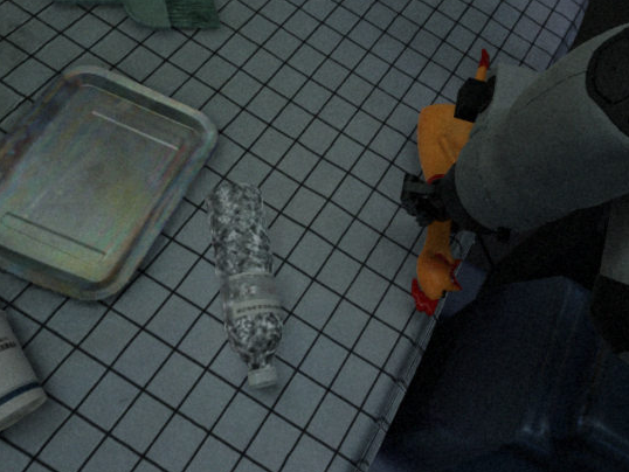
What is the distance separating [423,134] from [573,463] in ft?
1.379

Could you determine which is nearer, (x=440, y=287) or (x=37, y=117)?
(x=440, y=287)

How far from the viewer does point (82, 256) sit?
54.6cm

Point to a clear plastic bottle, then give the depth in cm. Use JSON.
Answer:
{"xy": [253, 285], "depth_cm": 50.0}

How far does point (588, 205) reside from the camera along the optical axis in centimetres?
30.1

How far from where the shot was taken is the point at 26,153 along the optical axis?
587mm

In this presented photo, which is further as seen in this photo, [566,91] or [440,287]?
[440,287]

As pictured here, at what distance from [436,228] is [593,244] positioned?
285mm

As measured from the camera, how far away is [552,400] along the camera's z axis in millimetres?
591

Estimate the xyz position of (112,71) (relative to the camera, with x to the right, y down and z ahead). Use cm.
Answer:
(-23.1, -18.9, 63.4)

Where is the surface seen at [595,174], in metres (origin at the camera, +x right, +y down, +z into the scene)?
(0.149, -0.032, 0.263)

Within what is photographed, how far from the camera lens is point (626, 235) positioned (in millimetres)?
299

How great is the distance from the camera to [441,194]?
17.81 inches

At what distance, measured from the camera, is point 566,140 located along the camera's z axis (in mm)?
262

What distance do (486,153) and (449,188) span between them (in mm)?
86

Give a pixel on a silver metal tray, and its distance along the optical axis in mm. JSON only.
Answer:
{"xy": [71, 213], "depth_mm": 565}

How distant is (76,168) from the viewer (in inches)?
23.12

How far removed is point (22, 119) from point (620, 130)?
1.910 feet

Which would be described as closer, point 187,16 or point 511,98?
point 511,98
